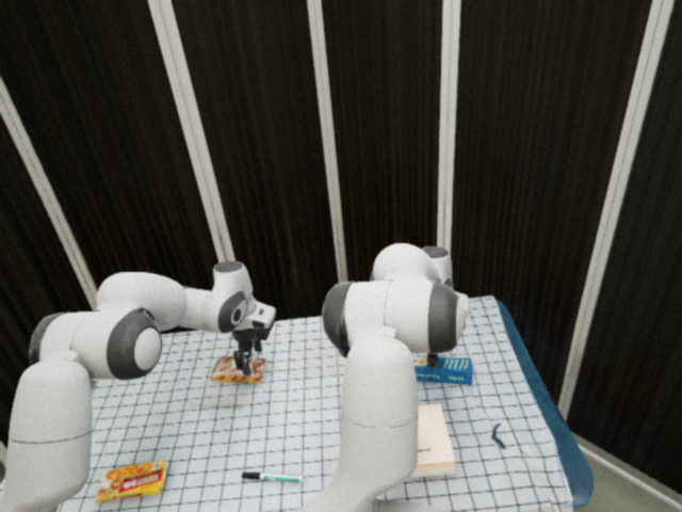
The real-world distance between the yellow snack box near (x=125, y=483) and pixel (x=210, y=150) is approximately 0.96 m.
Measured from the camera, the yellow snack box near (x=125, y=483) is 1.23 m away.
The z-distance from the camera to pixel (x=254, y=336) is 1.37 m.
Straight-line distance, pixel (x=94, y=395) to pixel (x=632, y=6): 1.68 m.
